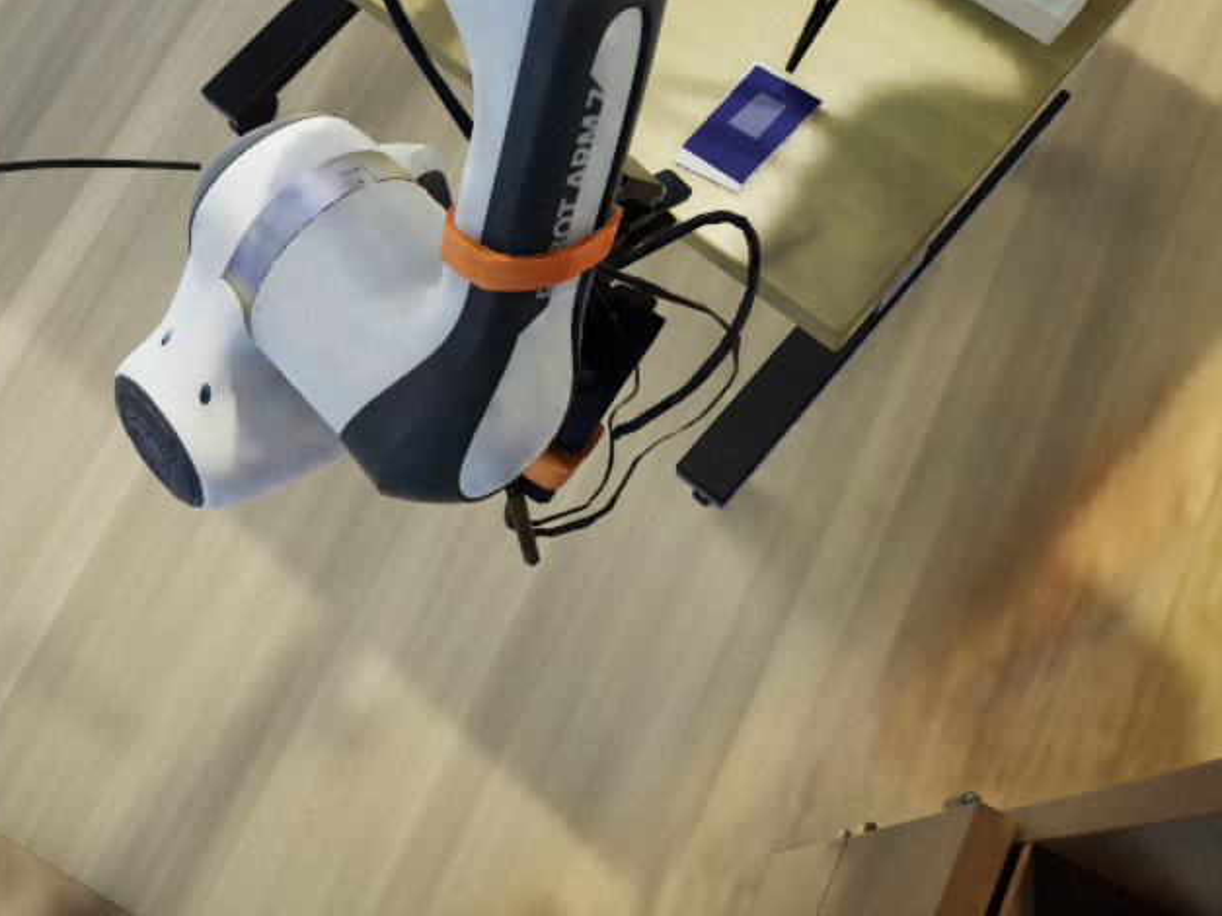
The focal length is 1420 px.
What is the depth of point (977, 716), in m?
1.57
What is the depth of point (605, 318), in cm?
63.7
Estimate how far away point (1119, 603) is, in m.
1.59
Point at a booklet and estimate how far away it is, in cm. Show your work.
Location: (749, 104)
Endpoints: (705, 179), (790, 80)
Apparent span = √((790 - 705)² + (179 - 80)²) = 130 px
True span ≈ 8.8 cm
Depth = focal length · true span / apparent span = 1420 · 8.8 / 130 = 96.1 cm
